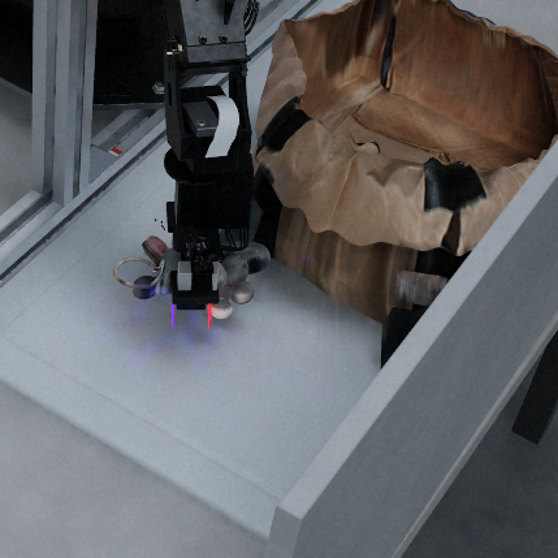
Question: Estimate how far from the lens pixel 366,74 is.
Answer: About 119.5 cm.

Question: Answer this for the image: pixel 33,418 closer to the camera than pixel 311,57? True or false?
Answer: True.

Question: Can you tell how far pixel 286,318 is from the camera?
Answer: About 99.3 cm.

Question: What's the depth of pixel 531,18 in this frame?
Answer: About 130.4 cm.

